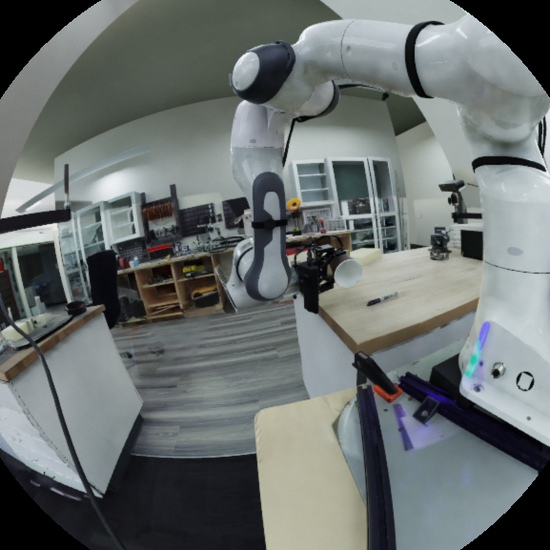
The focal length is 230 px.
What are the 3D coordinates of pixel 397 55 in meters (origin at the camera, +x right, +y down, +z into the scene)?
(0.134, -0.241, 0.137)

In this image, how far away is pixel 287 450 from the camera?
21.2 cm

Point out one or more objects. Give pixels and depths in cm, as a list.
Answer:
- brown paper cup [347,271]: 67.3 cm

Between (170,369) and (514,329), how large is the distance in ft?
7.54

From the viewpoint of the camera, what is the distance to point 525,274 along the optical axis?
0.12m

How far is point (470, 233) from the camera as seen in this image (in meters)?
0.82

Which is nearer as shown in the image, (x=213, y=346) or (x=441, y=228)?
(x=441, y=228)

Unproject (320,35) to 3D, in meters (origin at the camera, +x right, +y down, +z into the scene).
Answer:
(0.062, -0.329, 0.181)

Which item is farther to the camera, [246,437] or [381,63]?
[246,437]

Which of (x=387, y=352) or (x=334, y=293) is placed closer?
(x=387, y=352)

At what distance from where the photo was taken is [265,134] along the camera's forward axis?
0.36 metres

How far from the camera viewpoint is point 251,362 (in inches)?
74.29

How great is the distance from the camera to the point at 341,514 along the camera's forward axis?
0.384 feet

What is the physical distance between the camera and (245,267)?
459 millimetres

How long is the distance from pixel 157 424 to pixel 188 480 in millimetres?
543

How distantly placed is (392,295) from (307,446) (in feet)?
1.72

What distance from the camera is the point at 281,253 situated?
0.43 m

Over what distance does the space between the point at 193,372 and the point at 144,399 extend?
1.731ft
